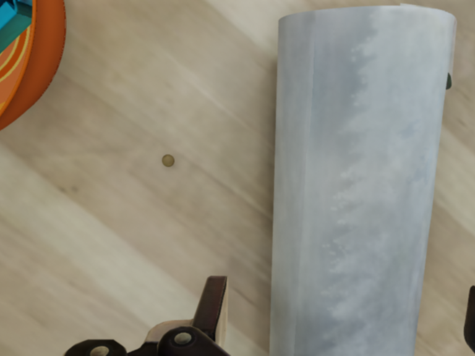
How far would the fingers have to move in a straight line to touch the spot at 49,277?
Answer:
~13.4 cm
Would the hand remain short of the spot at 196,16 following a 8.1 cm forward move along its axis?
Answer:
nope
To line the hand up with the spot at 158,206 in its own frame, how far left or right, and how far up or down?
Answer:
left by 7.7 cm, then up by 2.4 cm
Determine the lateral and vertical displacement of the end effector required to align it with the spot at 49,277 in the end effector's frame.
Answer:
left by 13.0 cm, then down by 1.0 cm
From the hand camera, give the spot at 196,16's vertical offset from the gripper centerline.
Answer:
up by 10.5 cm
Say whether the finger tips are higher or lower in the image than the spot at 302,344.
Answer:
higher
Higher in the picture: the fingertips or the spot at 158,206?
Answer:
the spot at 158,206
